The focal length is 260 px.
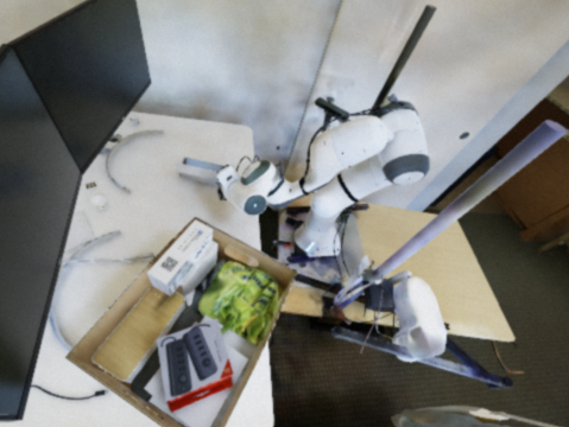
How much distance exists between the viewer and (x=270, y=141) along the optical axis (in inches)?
70.49

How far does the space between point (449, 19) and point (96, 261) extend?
1.82 metres

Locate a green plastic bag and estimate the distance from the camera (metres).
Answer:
(234, 291), 0.692 metres

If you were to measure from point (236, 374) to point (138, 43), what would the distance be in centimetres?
118.6

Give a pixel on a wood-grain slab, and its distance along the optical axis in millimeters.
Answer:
[122,344], 542 millimeters

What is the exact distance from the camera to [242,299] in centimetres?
68.0

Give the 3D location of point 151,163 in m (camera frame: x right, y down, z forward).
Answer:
(-0.595, -0.220, 1.109)

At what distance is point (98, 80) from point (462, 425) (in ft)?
5.34

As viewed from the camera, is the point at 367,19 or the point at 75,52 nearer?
the point at 75,52

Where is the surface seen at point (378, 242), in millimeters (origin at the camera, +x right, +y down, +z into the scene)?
(474, 155, 1412)

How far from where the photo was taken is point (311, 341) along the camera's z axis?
173.4 centimetres

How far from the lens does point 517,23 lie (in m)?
1.39

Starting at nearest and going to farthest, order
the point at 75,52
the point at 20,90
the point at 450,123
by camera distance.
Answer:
the point at 20,90
the point at 75,52
the point at 450,123

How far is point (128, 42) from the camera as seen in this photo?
0.91 m

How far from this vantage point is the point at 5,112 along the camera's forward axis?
0.45 m

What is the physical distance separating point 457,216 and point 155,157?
1128 mm

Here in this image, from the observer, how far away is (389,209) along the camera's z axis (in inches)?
62.59

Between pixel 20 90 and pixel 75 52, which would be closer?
pixel 20 90

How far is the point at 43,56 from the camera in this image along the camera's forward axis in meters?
0.56
